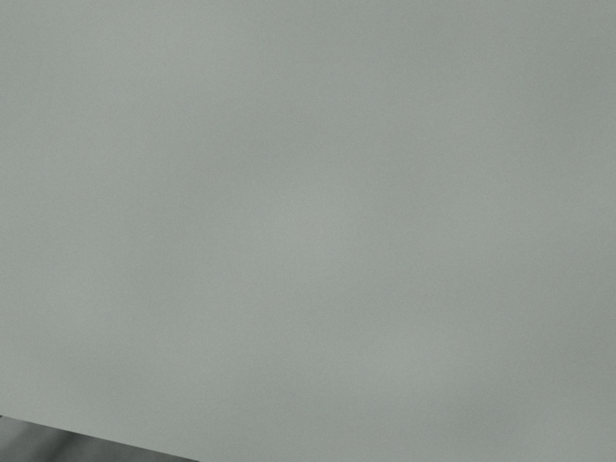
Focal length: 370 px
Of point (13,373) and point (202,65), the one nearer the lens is point (202,65).
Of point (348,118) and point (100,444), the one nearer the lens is point (348,118).
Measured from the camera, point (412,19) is 53.7 cm away.
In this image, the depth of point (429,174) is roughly 57.7 cm.
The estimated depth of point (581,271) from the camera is 59.5 cm.
